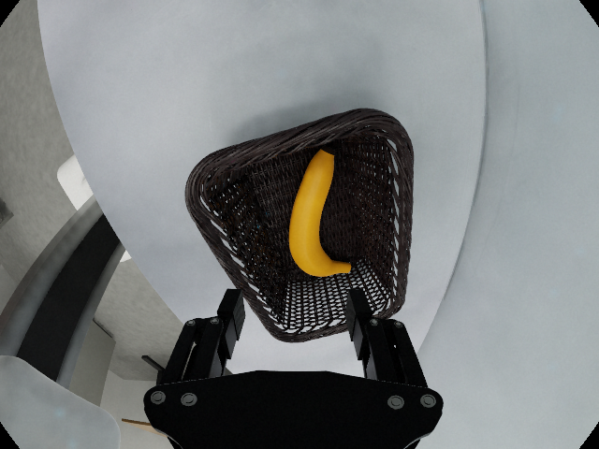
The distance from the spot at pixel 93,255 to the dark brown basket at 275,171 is 0.507 m.
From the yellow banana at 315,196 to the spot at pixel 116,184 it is 0.262 m.
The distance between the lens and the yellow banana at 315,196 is 0.279 m.
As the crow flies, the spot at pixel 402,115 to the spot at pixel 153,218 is 0.356 m.
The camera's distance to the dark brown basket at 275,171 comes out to 0.289 m.
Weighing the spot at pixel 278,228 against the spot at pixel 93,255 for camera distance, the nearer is the spot at pixel 278,228.
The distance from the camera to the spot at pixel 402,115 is 0.273 m.
